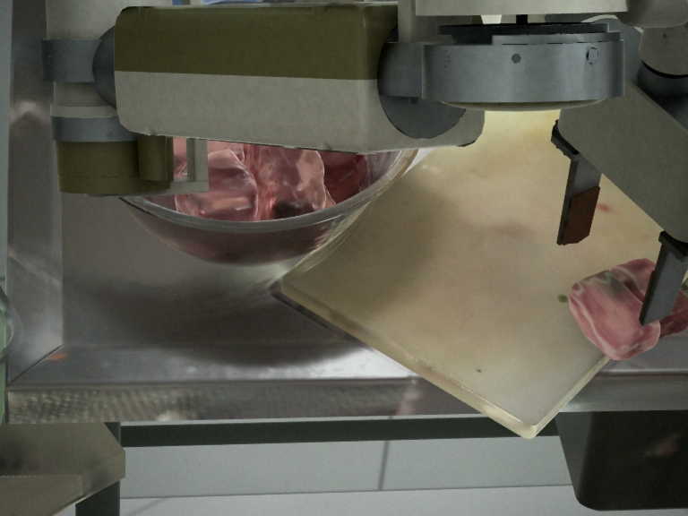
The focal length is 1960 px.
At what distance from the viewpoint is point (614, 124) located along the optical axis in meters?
1.306

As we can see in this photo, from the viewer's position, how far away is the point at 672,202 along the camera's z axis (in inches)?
50.44

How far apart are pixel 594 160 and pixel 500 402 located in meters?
0.180

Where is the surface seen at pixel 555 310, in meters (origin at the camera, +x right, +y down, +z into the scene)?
(0.155, 0.038, 1.435)

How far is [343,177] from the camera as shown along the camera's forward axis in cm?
148.0

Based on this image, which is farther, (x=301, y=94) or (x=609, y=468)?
(x=609, y=468)

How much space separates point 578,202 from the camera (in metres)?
1.397

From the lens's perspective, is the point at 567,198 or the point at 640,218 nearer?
the point at 567,198

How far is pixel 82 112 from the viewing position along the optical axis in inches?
41.81

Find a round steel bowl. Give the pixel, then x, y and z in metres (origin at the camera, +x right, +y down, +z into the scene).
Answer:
(259, 242), at (-0.060, -0.011, 1.396)

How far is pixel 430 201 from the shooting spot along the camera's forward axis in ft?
4.964

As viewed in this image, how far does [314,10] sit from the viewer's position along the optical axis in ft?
2.857

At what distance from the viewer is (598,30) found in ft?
2.607

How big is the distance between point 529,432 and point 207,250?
0.266 meters

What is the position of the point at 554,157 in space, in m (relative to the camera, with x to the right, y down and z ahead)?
(0.168, -0.080, 1.565)

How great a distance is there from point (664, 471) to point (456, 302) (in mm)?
319

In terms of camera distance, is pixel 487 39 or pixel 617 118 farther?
pixel 617 118

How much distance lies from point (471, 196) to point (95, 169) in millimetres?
511
